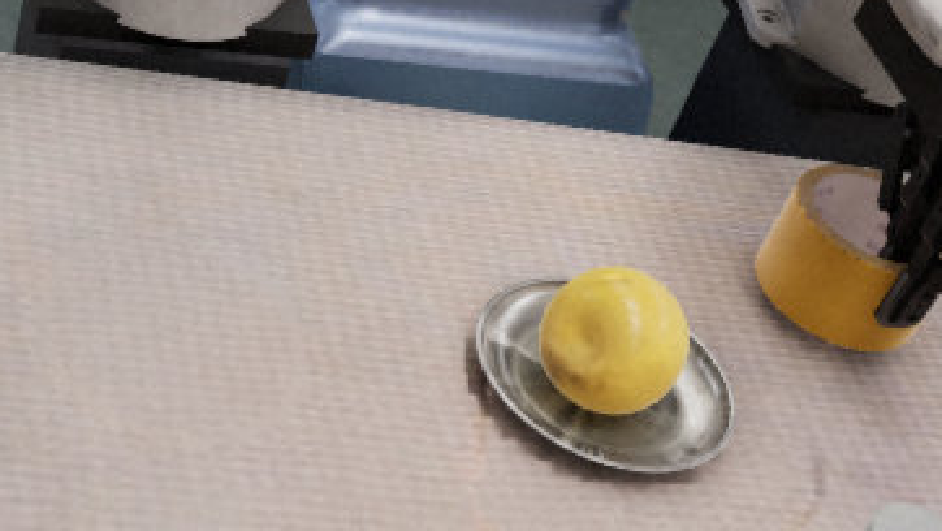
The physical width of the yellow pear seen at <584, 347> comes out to 7.2 centimetres.
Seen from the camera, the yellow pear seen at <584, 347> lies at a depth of 91.2 centimetres.
